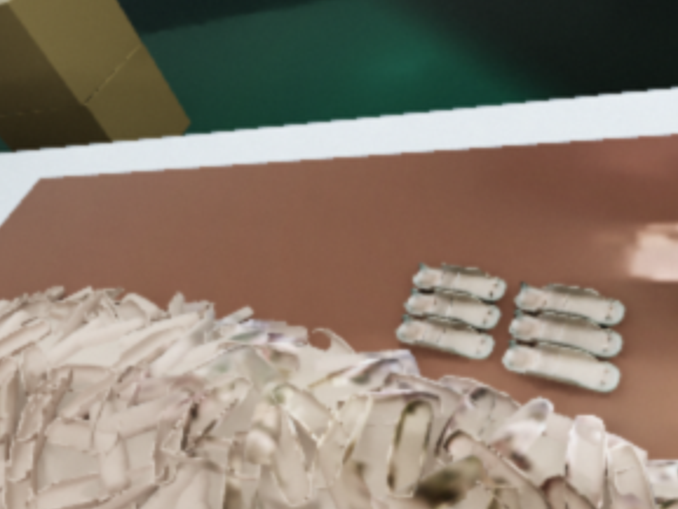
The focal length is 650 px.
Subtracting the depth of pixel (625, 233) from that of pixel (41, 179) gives 51.0 cm.
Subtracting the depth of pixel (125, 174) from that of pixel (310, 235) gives -26.1 cm.
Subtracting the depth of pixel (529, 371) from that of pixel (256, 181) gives 35.9 cm.
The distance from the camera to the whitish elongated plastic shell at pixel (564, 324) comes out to 56.1 cm.
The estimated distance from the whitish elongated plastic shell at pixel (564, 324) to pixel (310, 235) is 32.3 cm.
